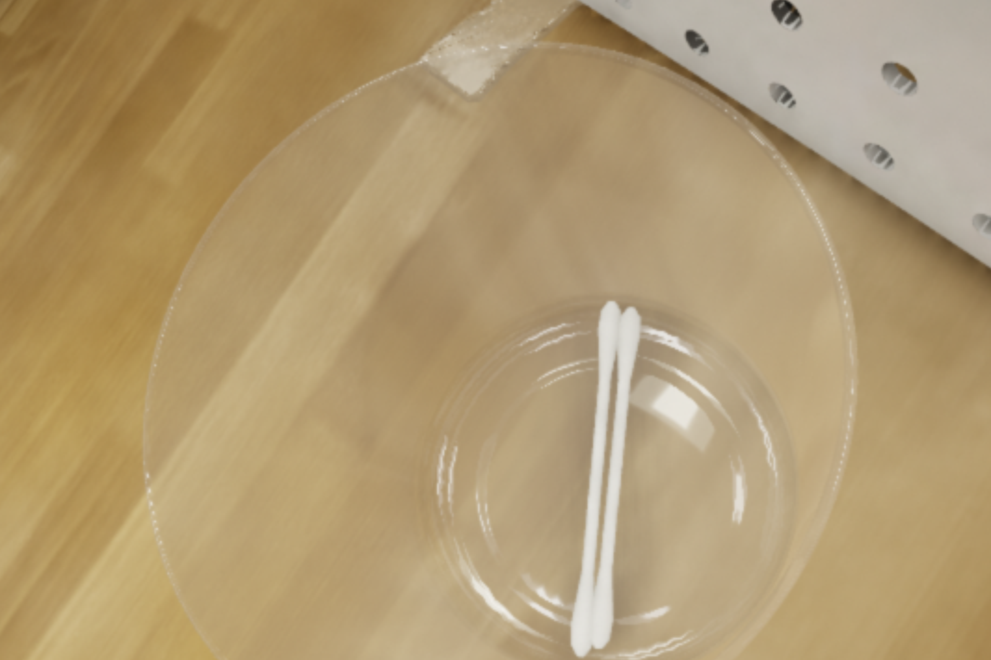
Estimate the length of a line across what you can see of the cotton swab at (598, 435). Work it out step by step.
Actual size ≈ 7.2 cm
Edges: (579, 655), (611, 301)
Size in pixels = sqrt((611 - 579)^2 + (655 - 301)^2) = 355 px
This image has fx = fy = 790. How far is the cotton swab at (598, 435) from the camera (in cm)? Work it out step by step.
Depth = focal length * actual size / size in pixels = 790 * 7.2 / 355 = 16.0 cm
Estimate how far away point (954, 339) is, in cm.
16.1
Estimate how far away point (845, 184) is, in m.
0.18
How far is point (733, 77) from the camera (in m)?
0.18
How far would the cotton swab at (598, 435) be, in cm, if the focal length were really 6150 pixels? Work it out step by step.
Depth = focal length * actual size / size in pixels = 6150 * 7.2 / 355 = 124.7 cm
